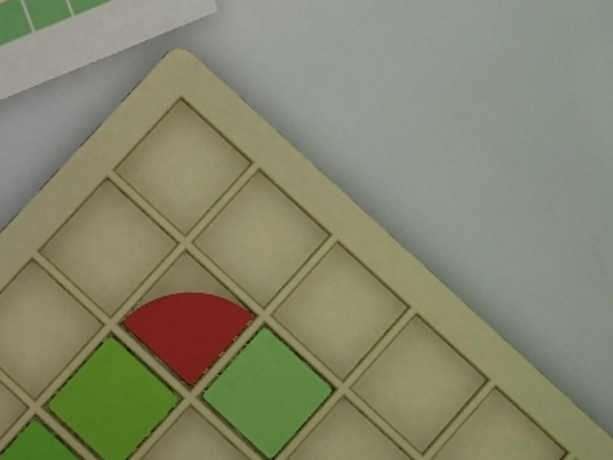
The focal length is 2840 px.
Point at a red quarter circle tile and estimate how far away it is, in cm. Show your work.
Location: (192, 339)
Edges: (161, 297), (222, 352)
Size in the image = √((222 − 161)² + (352 − 297)²) = 82 px
True size ≈ 2.2 cm
Depth = focal length × true size / size in the image = 2840 × 2.2 / 82 = 76.2 cm
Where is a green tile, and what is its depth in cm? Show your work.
Location: (276, 381)
Edges: (230, 361), (301, 424)
Size in the image = √((301 − 230)² + (424 − 361)²) = 95 px
True size ≈ 2.5 cm
Depth = focal length × true size / size in the image = 2840 × 2.5 / 95 = 74.7 cm
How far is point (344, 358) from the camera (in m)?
0.760
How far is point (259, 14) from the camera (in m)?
0.778
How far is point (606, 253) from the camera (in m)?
0.774
